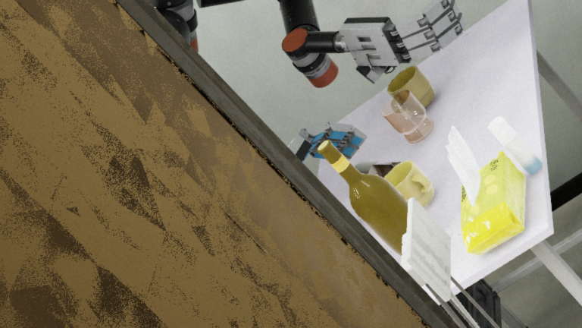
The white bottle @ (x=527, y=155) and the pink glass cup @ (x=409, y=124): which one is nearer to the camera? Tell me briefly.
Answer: Should be the white bottle.
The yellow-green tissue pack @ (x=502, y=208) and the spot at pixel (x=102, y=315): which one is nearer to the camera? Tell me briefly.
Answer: Should be the spot at pixel (x=102, y=315).
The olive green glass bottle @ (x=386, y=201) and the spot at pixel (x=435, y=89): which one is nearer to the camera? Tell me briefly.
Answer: Should be the olive green glass bottle @ (x=386, y=201).
